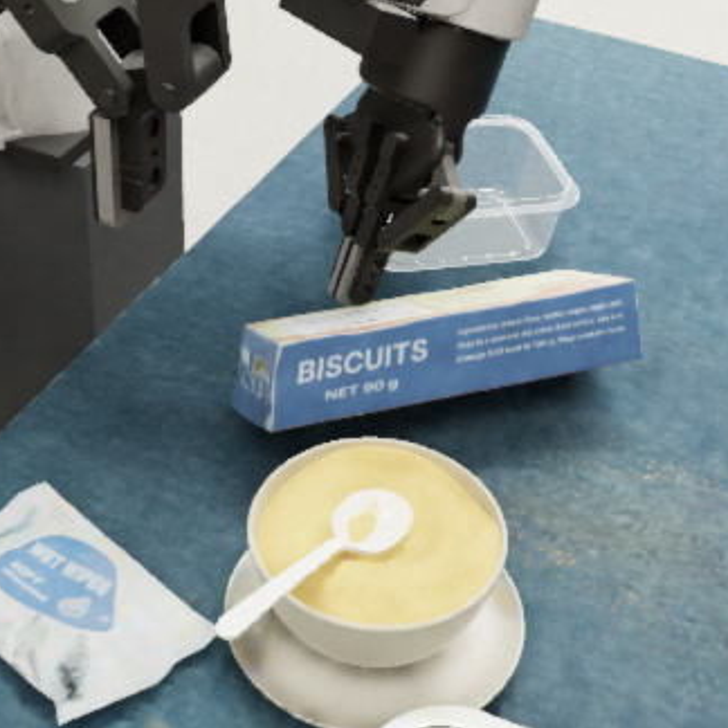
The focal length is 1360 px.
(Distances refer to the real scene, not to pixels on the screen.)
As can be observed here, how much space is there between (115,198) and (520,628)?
13.75 inches

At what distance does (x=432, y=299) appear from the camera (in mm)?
773

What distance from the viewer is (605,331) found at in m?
0.743

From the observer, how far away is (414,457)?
0.671m

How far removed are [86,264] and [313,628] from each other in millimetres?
500

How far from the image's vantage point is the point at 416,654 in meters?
0.607

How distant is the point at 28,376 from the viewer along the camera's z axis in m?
1.123

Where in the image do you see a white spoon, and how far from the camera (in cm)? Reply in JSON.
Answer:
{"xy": [396, 513], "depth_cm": 65.7}

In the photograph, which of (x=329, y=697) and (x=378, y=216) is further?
(x=378, y=216)

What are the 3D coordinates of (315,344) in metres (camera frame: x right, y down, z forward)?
(-0.024, -0.010, 0.691)

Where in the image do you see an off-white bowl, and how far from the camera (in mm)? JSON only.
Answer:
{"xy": [342, 639], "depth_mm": 593}

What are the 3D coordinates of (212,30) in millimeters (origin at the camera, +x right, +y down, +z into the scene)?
(-40, -88, 354)

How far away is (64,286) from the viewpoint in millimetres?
1044

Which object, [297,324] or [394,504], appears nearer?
[394,504]

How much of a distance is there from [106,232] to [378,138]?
340 millimetres

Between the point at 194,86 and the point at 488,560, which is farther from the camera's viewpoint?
the point at 488,560

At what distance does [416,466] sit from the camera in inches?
26.37

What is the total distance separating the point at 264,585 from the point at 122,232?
503 millimetres

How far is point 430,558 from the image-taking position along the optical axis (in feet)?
2.075
